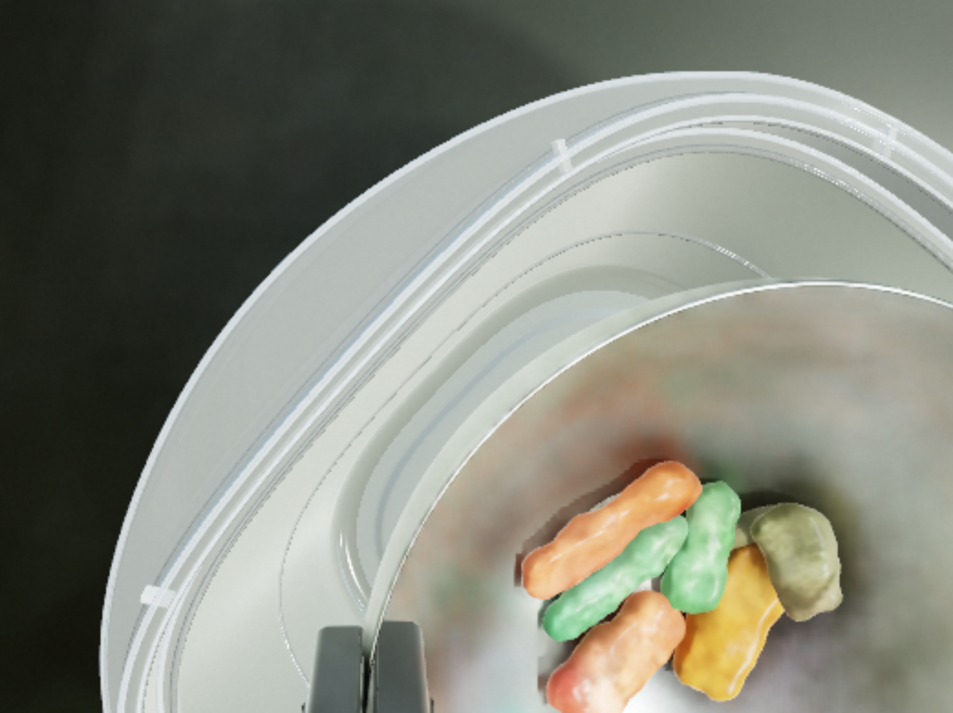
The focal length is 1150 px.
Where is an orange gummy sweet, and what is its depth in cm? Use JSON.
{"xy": [630, 642], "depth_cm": 21.5}
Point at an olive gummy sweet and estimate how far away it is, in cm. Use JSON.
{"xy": [809, 536], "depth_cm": 20.8}
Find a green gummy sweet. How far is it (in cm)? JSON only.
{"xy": [569, 611], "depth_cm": 21.2}
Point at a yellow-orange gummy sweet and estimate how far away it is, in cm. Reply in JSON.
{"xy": [717, 655], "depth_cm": 21.5}
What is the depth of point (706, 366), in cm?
19.8
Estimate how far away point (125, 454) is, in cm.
24.8
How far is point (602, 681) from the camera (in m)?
0.21
